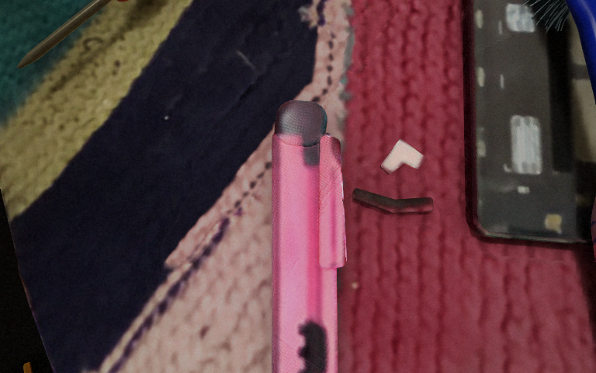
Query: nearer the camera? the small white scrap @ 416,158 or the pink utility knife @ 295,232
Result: the pink utility knife
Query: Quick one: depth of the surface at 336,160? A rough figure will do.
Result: 7 cm
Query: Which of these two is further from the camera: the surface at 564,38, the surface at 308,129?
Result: the surface at 564,38
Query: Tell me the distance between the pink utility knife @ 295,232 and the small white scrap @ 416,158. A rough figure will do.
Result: 5 cm
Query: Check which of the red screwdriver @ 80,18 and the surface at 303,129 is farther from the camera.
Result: the red screwdriver @ 80,18
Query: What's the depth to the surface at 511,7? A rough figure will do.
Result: 10 cm
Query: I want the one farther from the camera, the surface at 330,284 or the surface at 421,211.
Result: the surface at 421,211
